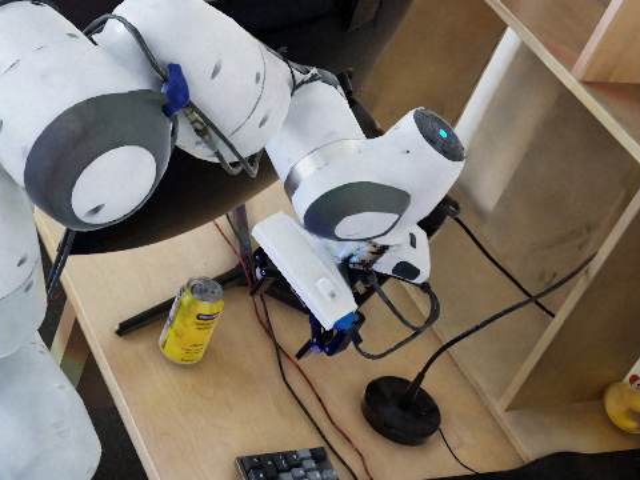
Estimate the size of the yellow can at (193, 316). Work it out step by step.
Physical size: about 13.0 cm
Endpoints: (175, 362), (209, 277)
Size in pixels = sqrt((209 - 175)^2 + (362 - 277)^2) = 92 px
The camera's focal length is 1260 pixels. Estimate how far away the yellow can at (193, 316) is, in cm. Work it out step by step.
Depth = focal length * physical size / size in pixels = 1260 * 13.0 / 92 = 178.0 cm
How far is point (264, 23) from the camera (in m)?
1.536
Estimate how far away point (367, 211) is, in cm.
120.4
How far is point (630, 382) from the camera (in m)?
1.946
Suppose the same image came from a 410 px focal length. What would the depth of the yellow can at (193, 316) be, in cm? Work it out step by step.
Depth = focal length * physical size / size in pixels = 410 * 13.0 / 92 = 57.9 cm
